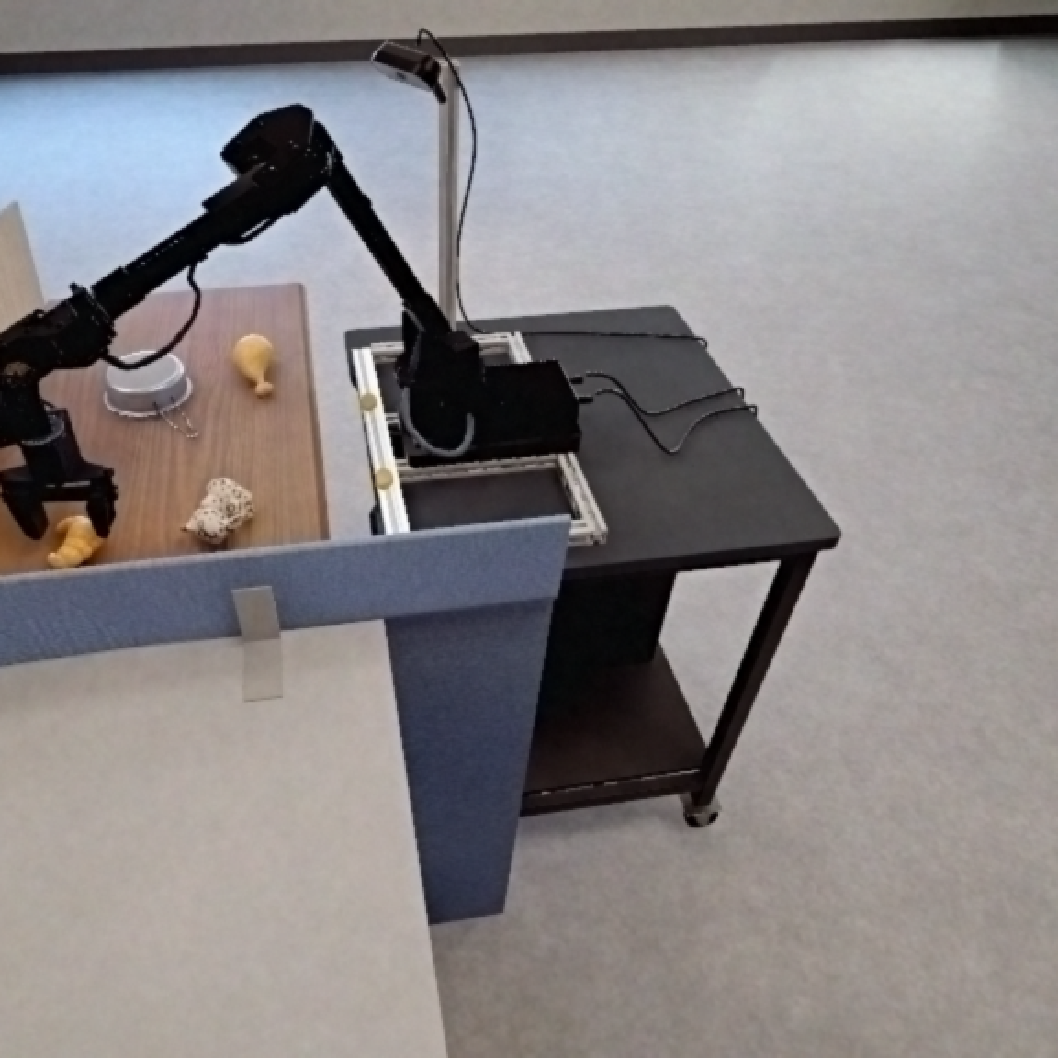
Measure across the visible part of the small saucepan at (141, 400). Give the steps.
Real size ≈ 9.1 cm
Opposite edges: (106, 404), (188, 395)
Size in the image = √((188 - 106)² + (404 - 395)²) = 82 px
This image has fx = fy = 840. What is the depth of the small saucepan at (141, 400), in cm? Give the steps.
Distance from the camera = focal length × real size / size in the image = 840 × 9.1 / 82 = 93.2 cm
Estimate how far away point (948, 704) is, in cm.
151.9
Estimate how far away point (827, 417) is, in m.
2.172
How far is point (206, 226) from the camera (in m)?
0.671
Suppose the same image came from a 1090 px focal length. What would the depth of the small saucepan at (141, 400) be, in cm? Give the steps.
Distance from the camera = focal length × real size / size in the image = 1090 × 9.1 / 82 = 121.0 cm
